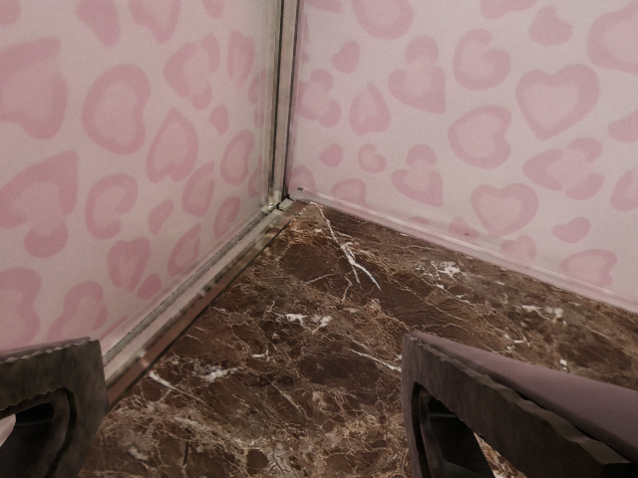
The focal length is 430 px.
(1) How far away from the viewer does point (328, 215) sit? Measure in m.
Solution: Point (328, 215) sits about 0.547m away.
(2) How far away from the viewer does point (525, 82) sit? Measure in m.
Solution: Point (525, 82) sits about 0.432m away.
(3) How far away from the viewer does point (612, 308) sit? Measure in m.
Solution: Point (612, 308) sits about 0.467m away.
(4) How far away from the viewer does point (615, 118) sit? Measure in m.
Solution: Point (615, 118) sits about 0.416m away.
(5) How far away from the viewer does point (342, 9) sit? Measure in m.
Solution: Point (342, 9) sits about 0.467m away.
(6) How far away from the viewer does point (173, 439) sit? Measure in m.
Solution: Point (173, 439) sits about 0.306m away.
